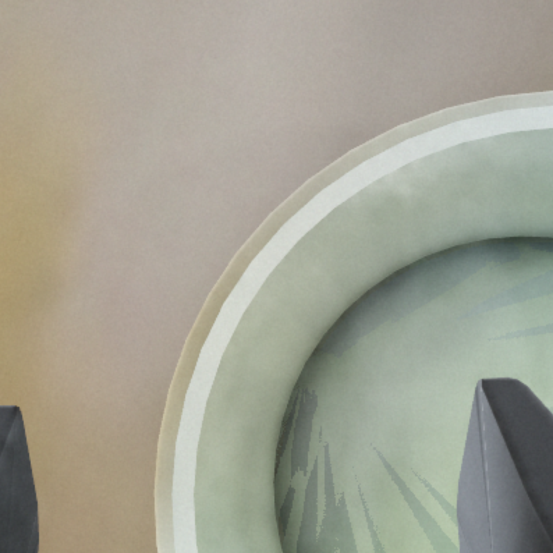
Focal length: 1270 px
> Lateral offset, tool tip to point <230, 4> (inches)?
0.1 in left
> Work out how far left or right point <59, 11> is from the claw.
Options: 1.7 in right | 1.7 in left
1.7 in left
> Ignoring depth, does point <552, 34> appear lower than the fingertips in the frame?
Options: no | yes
no
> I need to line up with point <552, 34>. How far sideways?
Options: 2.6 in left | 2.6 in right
2.6 in right
